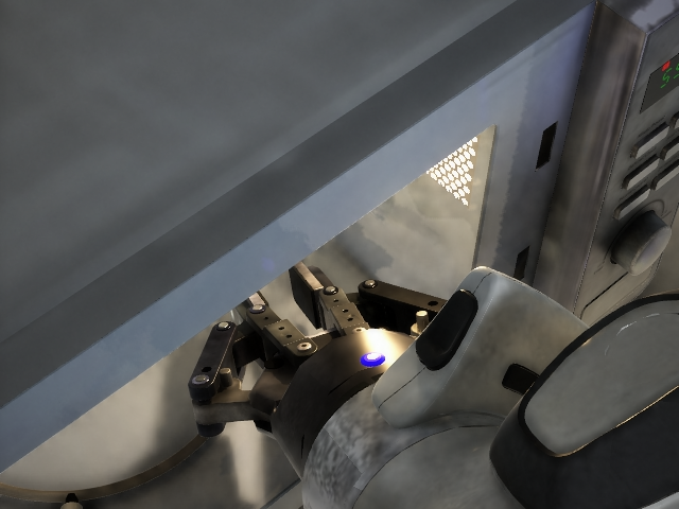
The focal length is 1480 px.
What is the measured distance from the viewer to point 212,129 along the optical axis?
21.56 inches

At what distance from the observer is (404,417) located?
52.8cm

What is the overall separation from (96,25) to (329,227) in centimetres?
12.3

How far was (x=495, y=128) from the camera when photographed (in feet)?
2.002

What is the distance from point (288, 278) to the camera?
0.773 metres

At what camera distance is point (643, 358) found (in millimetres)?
471

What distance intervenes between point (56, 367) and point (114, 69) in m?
0.134

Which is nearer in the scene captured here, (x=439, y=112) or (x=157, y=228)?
(x=157, y=228)

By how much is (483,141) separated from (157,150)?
5.96 inches

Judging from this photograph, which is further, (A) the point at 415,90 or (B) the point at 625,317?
(A) the point at 415,90

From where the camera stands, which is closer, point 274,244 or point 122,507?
point 274,244

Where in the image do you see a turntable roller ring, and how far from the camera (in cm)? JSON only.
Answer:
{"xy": [36, 494], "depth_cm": 68.6}

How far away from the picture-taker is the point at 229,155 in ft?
1.772

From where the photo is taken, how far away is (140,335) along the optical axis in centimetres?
50.9

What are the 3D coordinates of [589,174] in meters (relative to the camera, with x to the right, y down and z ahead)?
(0.113, -0.036, 0.667)

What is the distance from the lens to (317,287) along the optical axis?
2.311ft

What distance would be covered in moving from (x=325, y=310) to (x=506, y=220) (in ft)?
0.307

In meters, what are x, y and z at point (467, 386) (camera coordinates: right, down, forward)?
(0.046, 0.048, 0.534)
